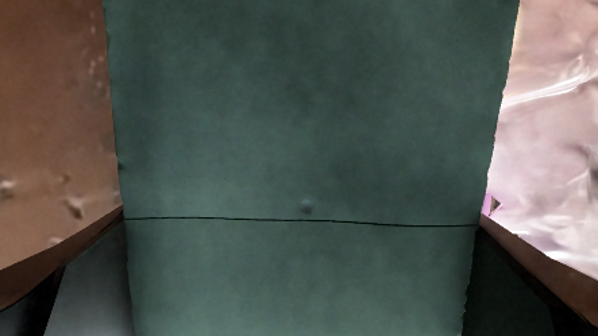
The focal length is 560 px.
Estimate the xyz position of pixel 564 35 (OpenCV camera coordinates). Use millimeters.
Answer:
(124, -63, 275)

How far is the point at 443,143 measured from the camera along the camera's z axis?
115 mm

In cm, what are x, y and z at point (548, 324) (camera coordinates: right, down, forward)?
(3.7, 2.4, 8.9)

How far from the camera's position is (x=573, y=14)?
0.281 meters

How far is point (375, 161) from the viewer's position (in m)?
0.116

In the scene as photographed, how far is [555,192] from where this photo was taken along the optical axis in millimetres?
357

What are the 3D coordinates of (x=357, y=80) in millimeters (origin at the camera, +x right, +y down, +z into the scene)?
(11, -17, 109)

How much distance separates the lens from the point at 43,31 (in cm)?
14.7

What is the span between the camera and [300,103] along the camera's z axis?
111 millimetres

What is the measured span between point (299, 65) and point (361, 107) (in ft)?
0.048

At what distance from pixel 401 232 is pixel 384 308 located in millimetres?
20

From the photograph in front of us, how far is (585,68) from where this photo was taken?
0.270m

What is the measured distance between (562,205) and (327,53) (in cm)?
29.4

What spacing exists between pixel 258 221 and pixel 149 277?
0.096ft

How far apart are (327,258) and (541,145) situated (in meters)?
0.288

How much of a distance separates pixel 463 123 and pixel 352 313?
49 millimetres

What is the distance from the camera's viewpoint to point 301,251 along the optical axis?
0.124 meters

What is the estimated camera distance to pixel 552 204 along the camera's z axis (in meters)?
0.361
